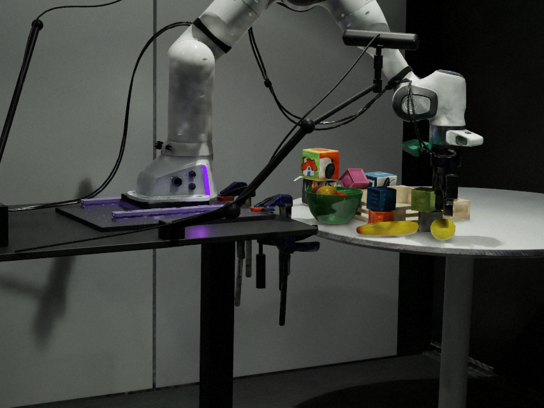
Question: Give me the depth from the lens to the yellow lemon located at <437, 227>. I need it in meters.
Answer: 3.30 m.

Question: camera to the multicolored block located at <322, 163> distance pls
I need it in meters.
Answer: 3.71 m.

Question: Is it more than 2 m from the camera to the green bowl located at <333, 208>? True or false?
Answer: True.

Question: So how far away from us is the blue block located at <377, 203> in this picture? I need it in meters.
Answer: 3.40 m.

